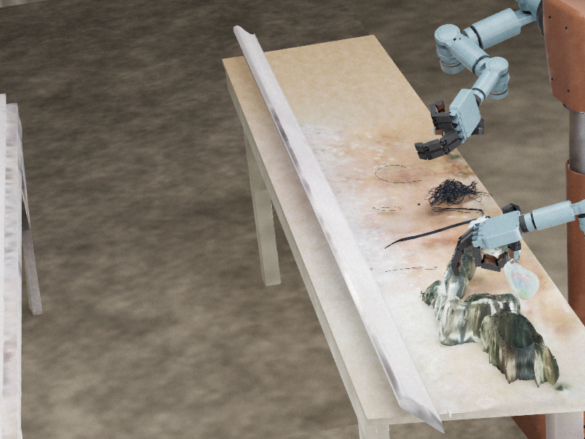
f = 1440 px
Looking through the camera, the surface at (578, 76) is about 3.8 m away.
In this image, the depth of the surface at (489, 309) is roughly 3.4 m.
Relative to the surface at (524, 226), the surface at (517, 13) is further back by 0.9 m.
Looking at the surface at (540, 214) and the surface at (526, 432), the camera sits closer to the surface at (540, 214).
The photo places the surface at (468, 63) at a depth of 4.1 m.
